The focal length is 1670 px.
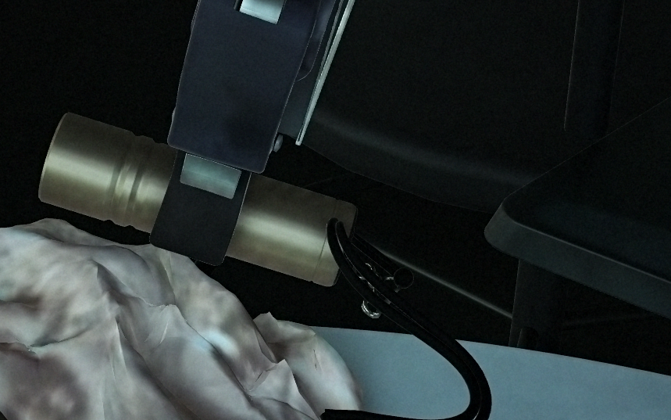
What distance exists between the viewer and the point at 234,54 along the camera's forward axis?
15.21 inches

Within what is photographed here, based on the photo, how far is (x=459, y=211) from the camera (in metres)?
2.39

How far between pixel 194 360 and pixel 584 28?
0.33 m

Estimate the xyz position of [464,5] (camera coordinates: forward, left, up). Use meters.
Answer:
(1.518, -0.117, 0.186)

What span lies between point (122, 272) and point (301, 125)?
0.14 metres

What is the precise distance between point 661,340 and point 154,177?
67.70 inches

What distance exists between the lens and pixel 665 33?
148.2 cm

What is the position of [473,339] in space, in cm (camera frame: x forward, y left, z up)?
(208.8, -17.3, -16.2)

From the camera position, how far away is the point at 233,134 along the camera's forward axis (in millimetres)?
410

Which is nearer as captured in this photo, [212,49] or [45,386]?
[212,49]

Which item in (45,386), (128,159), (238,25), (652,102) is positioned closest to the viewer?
(238,25)

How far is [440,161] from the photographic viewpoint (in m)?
1.25

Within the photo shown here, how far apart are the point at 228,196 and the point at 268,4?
0.251 feet

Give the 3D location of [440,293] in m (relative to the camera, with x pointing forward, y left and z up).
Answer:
(2.185, -0.138, -0.109)

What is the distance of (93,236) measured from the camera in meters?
0.59

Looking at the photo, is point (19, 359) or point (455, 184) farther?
point (455, 184)

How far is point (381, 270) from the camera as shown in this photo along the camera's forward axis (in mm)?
2231

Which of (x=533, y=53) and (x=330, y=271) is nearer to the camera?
(x=330, y=271)

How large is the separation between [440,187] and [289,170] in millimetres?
1233

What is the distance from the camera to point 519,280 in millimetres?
1600

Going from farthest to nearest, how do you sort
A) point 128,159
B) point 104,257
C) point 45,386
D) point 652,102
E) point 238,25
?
point 652,102, point 104,257, point 45,386, point 128,159, point 238,25

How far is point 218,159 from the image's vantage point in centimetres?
41.9

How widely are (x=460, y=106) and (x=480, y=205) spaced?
0.10m
